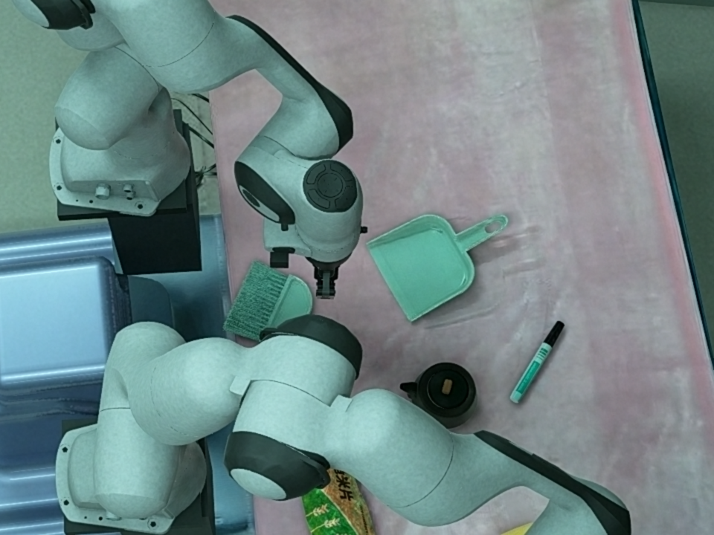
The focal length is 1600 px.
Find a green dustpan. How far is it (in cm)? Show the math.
Position in the image: (414, 273)
Endpoints: (386, 283), (504, 216)
Size in the image = √((504 - 386)² + (283 - 216)²) = 136 px
Real size ≈ 21.0 cm
Distance = focal length × real size / size in the image = 1600 × 21.0 / 136 = 247.1 cm
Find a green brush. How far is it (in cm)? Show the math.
Position in the image: (279, 305)
Endpoints: (257, 340), (285, 275)
Size in the image = √((285 - 257)² + (340 - 275)²) = 71 px
Real size ≈ 11.1 cm
Distance = focal length × real size / size in the image = 1600 × 11.1 / 71 = 250.1 cm
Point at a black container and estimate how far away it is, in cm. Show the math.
Position in the image: (421, 395)
Endpoints: (425, 370), (467, 420)
Size in the image = √((467 - 425)² + (420 - 370)²) = 65 px
Real size ≈ 9.9 cm
Distance = focal length × real size / size in the image = 1600 × 9.9 / 65 = 243.7 cm
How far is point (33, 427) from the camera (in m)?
2.57
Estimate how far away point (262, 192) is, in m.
2.06
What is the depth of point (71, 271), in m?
2.48
